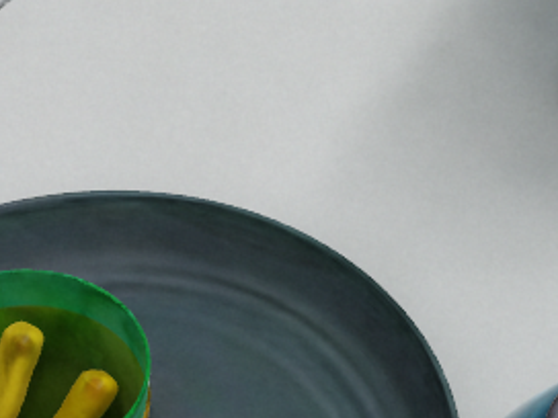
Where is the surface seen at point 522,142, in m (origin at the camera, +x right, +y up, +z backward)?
(0.109, 0.030, -0.736)

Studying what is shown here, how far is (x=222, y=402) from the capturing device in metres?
0.61

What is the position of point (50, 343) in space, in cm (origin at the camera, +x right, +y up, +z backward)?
(-7.3, -4.3, -51.3)

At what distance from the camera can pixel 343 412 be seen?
60.8cm

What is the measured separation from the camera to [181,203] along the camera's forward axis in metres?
0.65

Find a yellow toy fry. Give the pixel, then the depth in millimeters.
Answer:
(95,390), 490 millimeters

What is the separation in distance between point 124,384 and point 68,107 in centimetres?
26.4

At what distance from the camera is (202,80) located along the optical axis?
0.76 metres

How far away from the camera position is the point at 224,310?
64.3 centimetres

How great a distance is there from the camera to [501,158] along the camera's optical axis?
72.7cm

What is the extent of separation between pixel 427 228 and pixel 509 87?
0.11 m

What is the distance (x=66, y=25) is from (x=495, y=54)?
8.12 inches

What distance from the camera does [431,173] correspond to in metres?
0.72

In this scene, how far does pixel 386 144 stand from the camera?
0.73m
